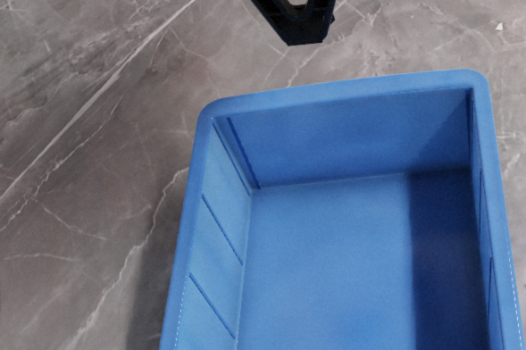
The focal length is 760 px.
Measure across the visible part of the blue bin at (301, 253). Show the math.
Physical size ≈ 13.1 cm
Edges: (163, 319), (519, 308)
Size in the image = √((519 - 163)² + (319 - 308)²) = 356 px
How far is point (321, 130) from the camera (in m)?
0.357
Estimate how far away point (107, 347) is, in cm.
35.9
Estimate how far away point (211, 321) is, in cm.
31.8
